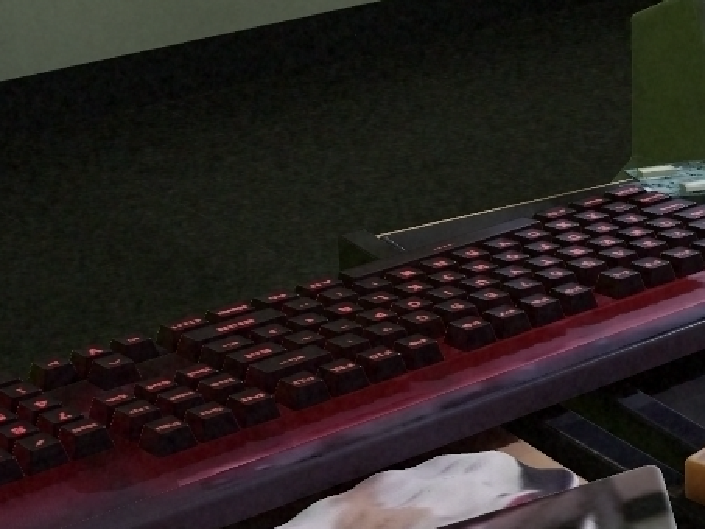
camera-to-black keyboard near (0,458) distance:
73 cm.
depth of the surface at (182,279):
301 cm.
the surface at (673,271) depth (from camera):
88 cm.
